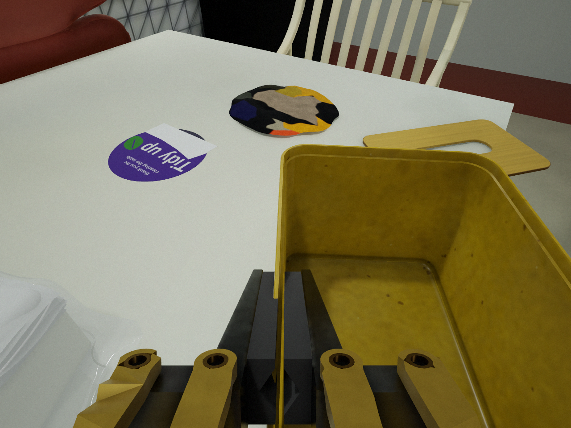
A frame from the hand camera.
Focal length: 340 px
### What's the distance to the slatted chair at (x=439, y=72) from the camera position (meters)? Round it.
It's 0.94 m away.

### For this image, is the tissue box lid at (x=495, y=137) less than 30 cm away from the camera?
Nope.

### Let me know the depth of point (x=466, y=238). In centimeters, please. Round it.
Close to 22 cm.

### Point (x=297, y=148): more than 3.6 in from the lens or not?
Yep.

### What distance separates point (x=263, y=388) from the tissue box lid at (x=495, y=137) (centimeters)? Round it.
They're about 51 cm apart.

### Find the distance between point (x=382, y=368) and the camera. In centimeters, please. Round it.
Approximately 9 cm.

